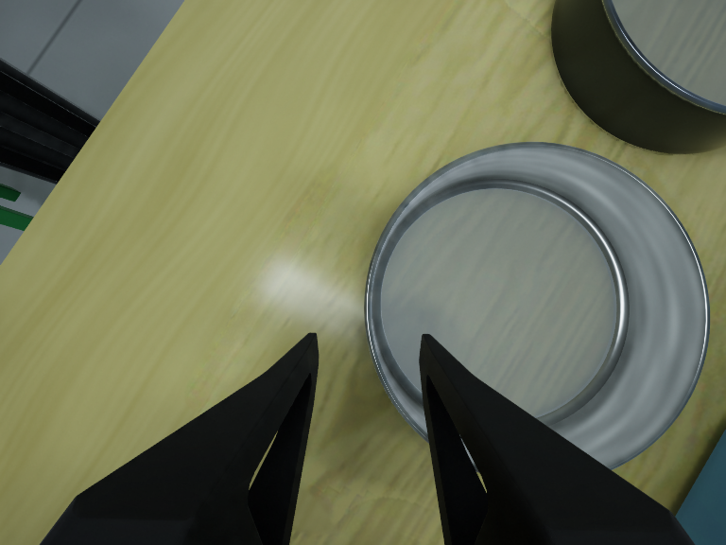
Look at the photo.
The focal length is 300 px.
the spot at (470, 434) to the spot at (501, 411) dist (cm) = 0.8
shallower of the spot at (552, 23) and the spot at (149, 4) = spot at (552, 23)
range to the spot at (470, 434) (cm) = 6.3
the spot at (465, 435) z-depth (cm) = 6.6
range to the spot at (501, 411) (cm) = 6.3
